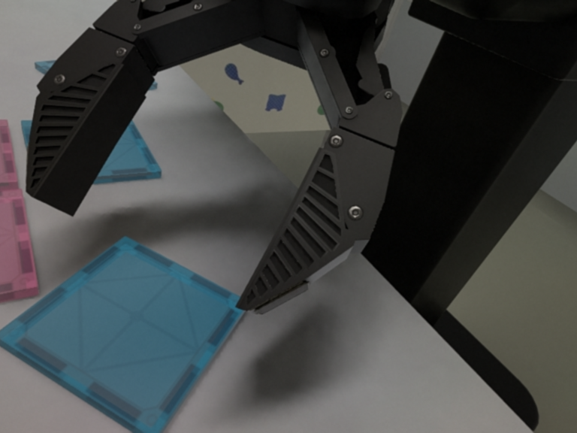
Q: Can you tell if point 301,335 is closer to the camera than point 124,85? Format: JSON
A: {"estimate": false}
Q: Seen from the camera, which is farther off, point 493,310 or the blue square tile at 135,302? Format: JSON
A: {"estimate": "point 493,310"}
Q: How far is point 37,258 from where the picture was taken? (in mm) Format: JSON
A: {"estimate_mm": 188}
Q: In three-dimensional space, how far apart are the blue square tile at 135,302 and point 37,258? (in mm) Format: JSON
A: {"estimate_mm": 56}
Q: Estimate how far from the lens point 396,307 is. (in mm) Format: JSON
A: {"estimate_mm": 231}
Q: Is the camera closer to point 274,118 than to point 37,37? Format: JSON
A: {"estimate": false}
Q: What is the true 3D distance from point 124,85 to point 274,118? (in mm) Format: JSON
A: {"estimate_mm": 907}
